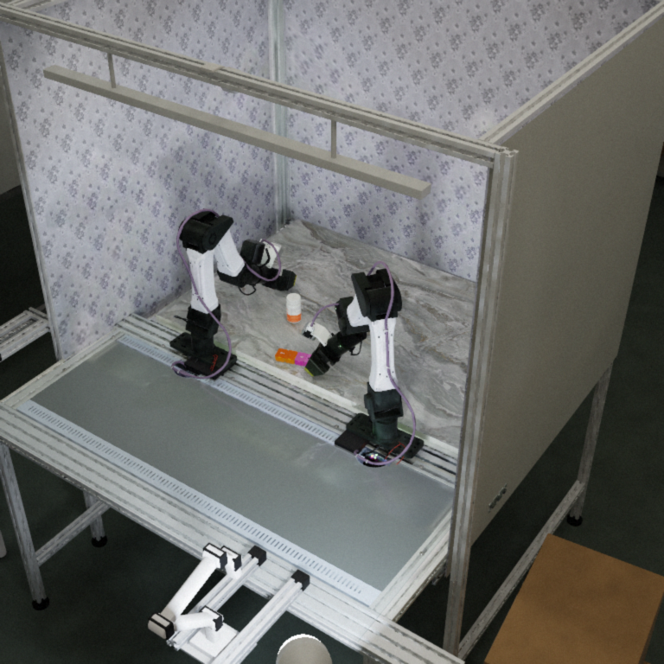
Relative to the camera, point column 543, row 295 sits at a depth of seven feet.
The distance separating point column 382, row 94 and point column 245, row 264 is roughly two feet.
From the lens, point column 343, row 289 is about ten feet away.
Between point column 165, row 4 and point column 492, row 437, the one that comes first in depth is point column 492, row 437.
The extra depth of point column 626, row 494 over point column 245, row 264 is two feet.
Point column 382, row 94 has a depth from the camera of ten feet.
